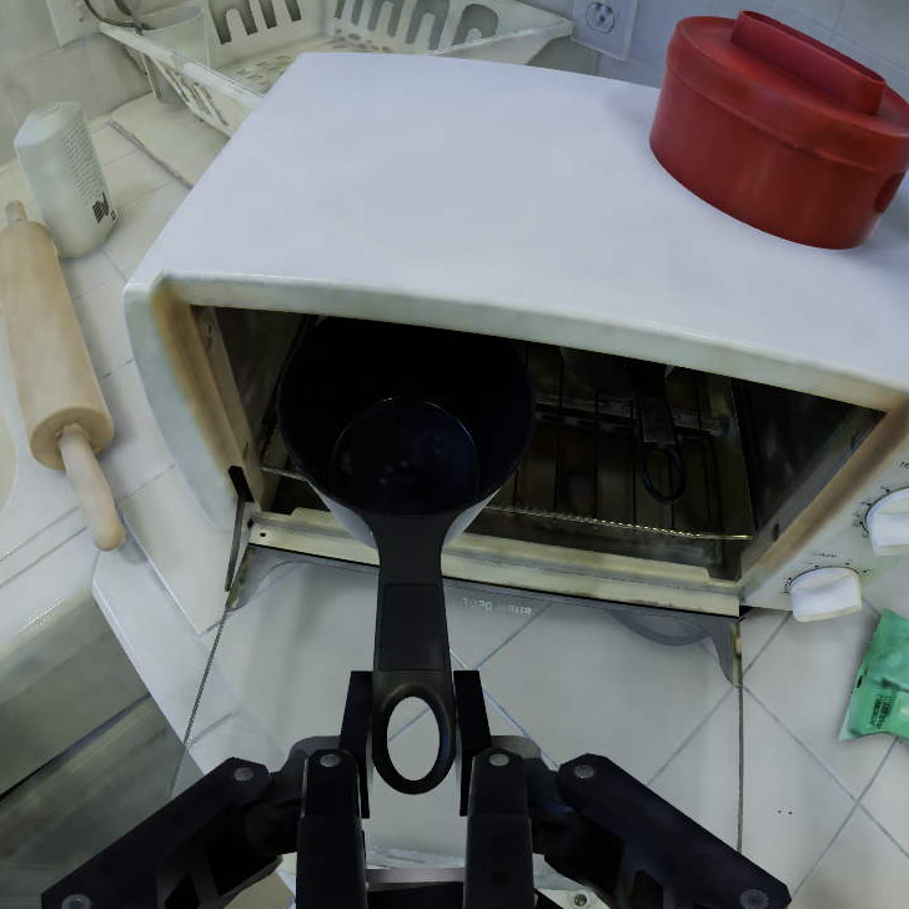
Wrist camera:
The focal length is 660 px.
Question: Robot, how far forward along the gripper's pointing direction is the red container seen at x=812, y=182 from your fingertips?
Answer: About 65 mm along the axis.

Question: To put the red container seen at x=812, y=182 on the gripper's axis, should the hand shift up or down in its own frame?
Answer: For pointing at the red container seen at x=812, y=182, the required vertical shift in the gripper's frame is up.

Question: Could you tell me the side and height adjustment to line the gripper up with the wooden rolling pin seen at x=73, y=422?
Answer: Needs 217 mm to the left and 52 mm up to point at the wooden rolling pin seen at x=73, y=422.

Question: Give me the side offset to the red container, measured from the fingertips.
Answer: Roughly 154 mm to the right.

